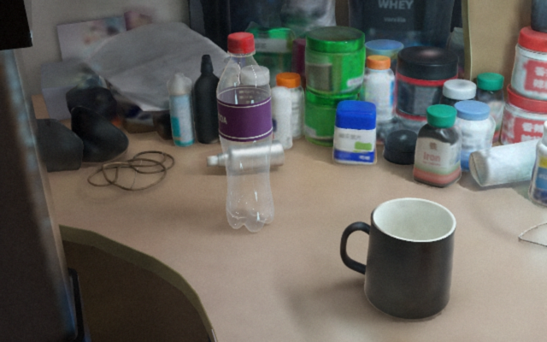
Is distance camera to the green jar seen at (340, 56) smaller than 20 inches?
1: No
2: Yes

1

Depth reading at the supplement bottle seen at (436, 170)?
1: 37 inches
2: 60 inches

1

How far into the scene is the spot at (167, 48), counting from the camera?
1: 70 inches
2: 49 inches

2

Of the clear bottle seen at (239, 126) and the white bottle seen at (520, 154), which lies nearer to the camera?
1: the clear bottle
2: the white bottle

1

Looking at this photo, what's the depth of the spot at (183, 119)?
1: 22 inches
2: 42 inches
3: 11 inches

2

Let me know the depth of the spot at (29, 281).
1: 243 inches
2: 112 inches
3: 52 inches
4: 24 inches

4

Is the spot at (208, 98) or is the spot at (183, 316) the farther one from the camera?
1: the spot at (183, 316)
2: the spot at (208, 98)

1

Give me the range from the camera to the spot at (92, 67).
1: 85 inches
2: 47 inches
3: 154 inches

2

